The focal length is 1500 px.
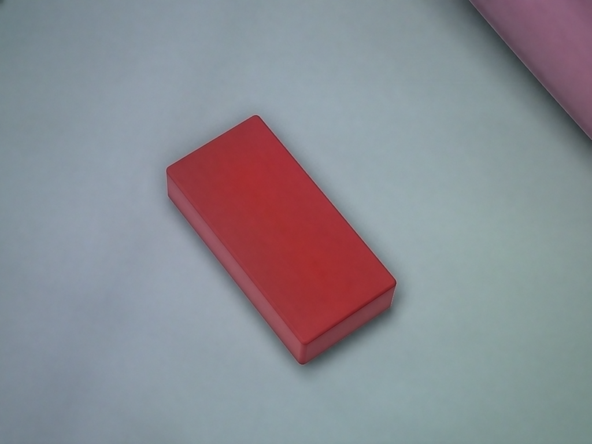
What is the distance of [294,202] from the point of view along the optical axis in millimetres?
377

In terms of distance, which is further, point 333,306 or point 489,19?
point 489,19

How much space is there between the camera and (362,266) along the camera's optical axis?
0.37 m

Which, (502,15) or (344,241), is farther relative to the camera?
(502,15)

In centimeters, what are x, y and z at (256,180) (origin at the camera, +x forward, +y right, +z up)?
(37.9, -1.0, 1.0)

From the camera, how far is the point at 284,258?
0.37 metres

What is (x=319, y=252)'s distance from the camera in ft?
1.22

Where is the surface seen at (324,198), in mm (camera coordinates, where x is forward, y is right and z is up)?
(378, 7, 6)

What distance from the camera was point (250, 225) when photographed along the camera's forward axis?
1.224ft

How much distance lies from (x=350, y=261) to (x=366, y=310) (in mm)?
13

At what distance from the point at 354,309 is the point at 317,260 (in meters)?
0.02

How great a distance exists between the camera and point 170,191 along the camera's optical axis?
38.6 centimetres

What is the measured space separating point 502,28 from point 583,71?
0.03m

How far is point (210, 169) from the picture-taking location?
38.0 cm

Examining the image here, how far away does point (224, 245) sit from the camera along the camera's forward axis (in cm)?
37.1

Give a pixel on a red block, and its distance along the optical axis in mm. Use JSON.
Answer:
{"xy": [287, 232], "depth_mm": 373}
